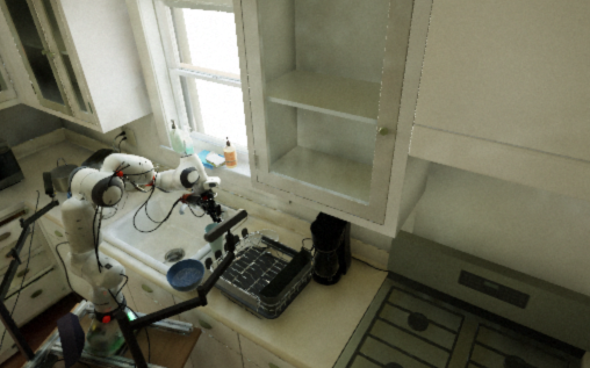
How far does the large green pump bottle at [179, 137] lie from the point of view of this shot?
Answer:
2.24 m
How far is the spot at [498, 23] from where the picture was taken?
Answer:
0.86 m
How far is the orange soap bottle at [231, 151] from where the picture was taken?
Answer:
2.07 m
What is the depth value of the dish rack at [280, 246]?
Answer:
1.84 m
Measure how far the orange soap bottle at [231, 151] and the spot at [50, 303] are from each other.
Answer:
1.85 m
